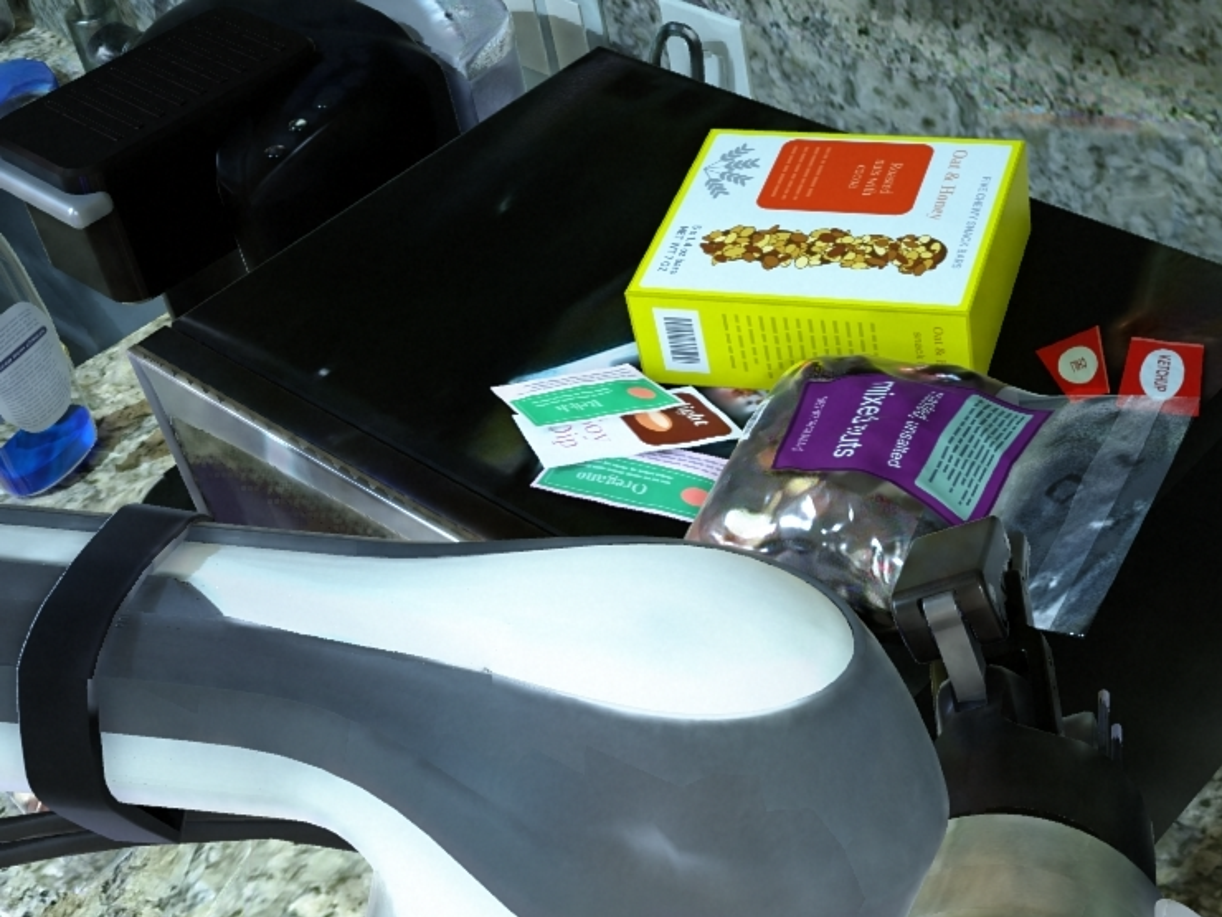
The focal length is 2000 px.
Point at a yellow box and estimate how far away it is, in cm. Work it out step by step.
Pixel: (795, 204)
Edges: (644, 256), (1018, 270)
Apparent size = √((1018 − 644)² + (270 − 256)²) = 374 px
Real size ≈ 17.0 cm
Distance from the camera = focal length × real size / apparent size = 2000 × 17.0 / 374 = 90.9 cm
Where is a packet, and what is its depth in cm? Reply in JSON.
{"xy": [606, 478], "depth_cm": 85.7}
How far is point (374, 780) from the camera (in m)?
0.331
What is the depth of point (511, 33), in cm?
119.0
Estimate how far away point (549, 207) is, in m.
1.022
